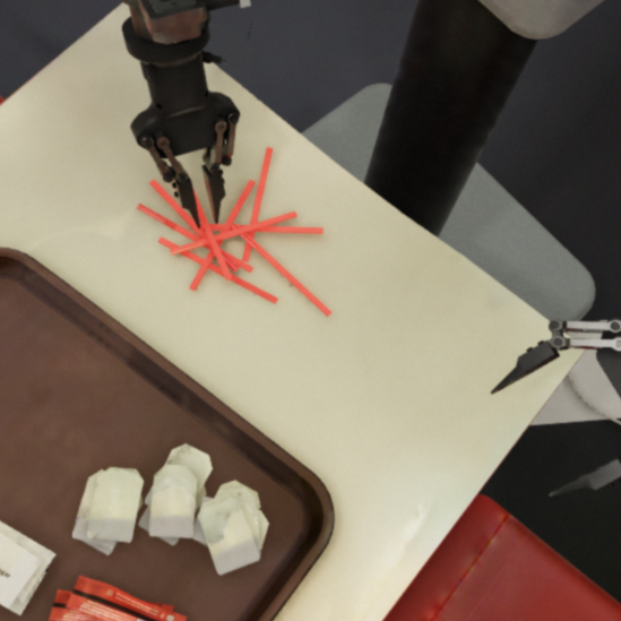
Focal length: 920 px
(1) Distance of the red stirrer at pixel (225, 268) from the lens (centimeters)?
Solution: 86.1 cm.
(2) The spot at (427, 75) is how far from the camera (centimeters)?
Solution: 95.6 cm.
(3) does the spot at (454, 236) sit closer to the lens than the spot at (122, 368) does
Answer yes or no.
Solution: No.
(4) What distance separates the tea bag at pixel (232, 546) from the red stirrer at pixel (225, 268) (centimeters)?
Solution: 25.6 cm.
